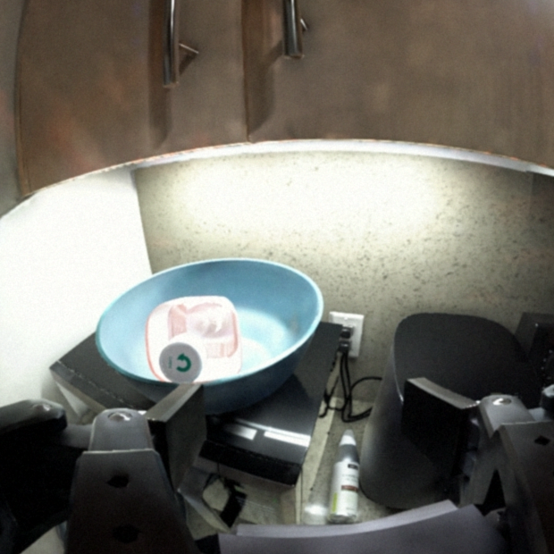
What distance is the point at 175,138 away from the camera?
0.203 metres

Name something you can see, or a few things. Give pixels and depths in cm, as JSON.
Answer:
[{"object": "black cable", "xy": [348, 379], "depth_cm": 56.3}]

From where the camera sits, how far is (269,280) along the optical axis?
0.457 m

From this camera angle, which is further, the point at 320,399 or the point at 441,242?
the point at 441,242

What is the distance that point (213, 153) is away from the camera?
51.7cm

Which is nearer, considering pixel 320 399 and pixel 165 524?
pixel 165 524

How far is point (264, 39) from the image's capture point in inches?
5.83

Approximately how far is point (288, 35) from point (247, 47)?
0.187ft

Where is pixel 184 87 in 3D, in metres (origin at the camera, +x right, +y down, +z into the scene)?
(-0.076, -0.155, 0.181)

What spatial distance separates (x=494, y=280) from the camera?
41.5cm

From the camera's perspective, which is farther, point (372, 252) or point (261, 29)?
point (372, 252)

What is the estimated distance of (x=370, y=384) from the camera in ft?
2.009

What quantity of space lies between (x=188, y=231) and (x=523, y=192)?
0.688m

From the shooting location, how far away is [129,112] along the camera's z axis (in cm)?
20.5

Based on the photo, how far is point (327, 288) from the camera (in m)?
0.545

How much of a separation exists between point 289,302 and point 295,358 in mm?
164

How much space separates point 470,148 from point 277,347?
0.357 m

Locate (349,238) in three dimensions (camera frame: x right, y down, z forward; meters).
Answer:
(0.132, -0.070, 0.488)
